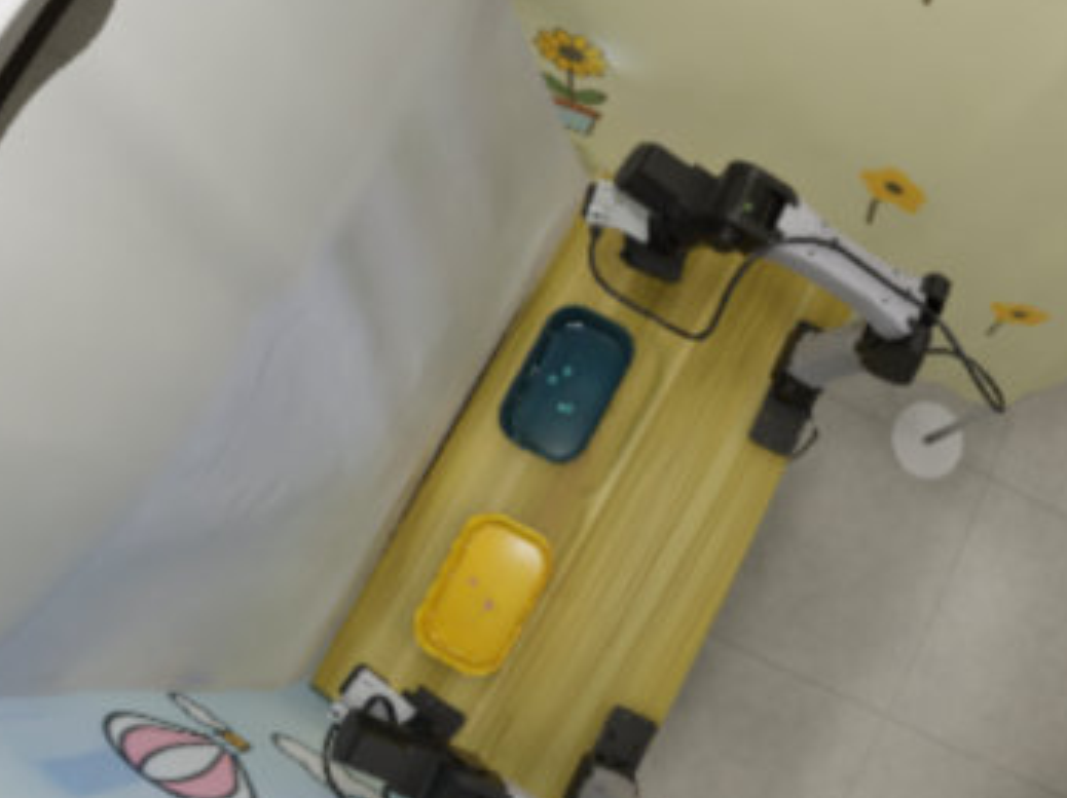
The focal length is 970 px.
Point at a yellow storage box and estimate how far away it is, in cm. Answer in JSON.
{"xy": [513, 571], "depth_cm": 136.5}
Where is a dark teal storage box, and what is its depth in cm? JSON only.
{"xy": [553, 435], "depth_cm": 139.9}
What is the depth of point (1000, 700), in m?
1.945
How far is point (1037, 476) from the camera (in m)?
2.039
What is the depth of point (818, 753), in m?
1.963
